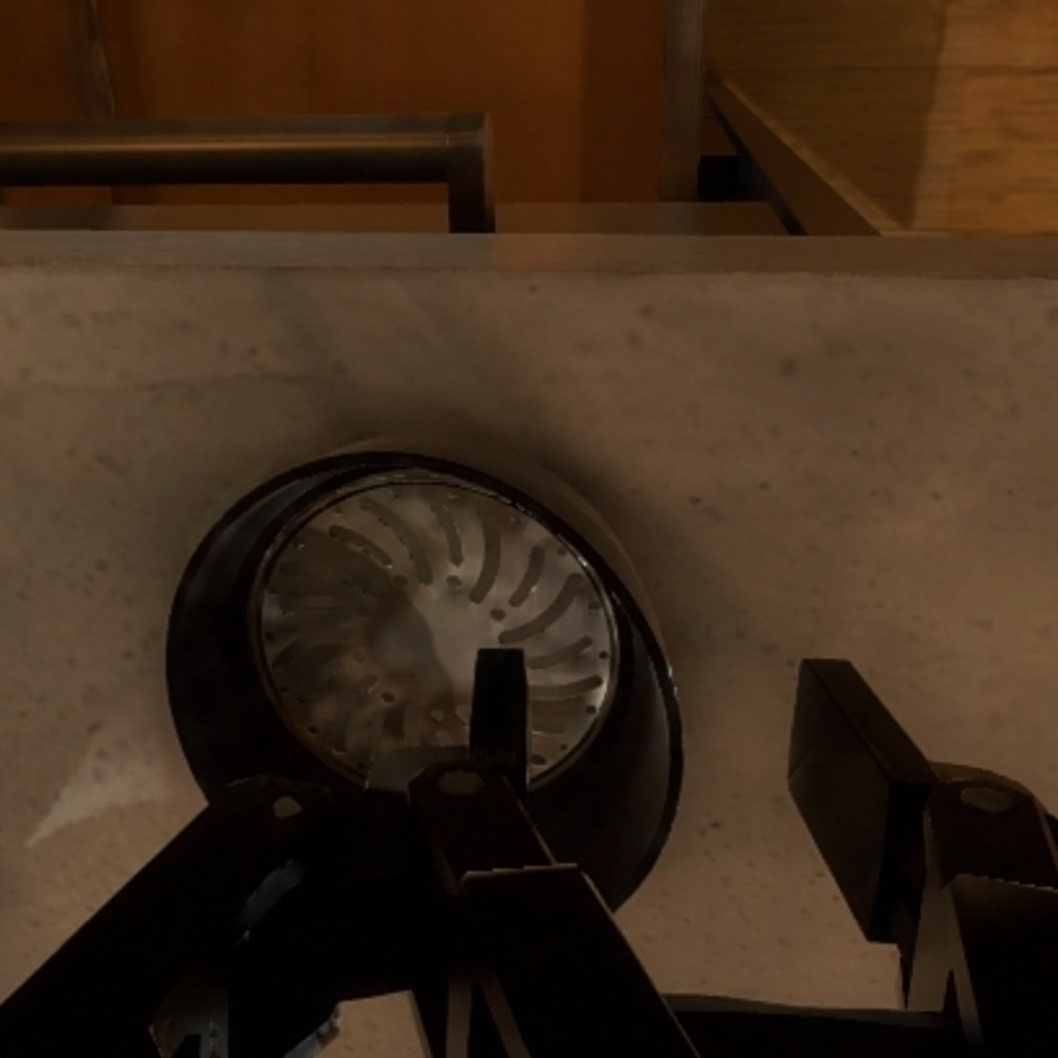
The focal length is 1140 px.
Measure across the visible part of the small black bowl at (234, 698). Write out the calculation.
Physical size ≈ 8.6 cm
Edges: (181, 576), (679, 713)
Apparent size = sqrt((679 - 181)^2 + (713 - 576)^2) = 517 px
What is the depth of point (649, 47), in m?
0.452
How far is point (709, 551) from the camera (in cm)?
19.8
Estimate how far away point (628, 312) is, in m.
0.185
